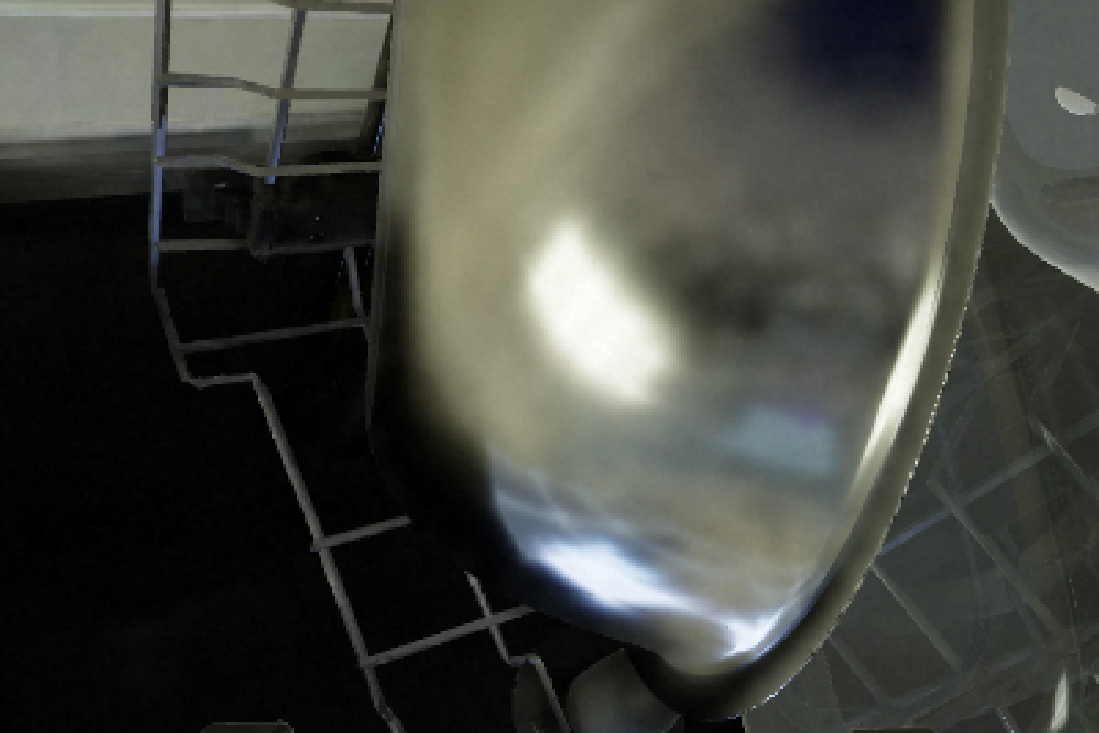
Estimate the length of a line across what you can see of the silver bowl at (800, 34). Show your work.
Actual size: about 12.0 cm
Opposite edges: (384, 135), (991, 188)
Size in the image = sqrt((991 - 384)^2 + (188 - 135)^2) = 609 px
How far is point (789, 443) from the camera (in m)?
0.20
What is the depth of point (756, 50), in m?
0.18
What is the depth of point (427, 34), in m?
0.20
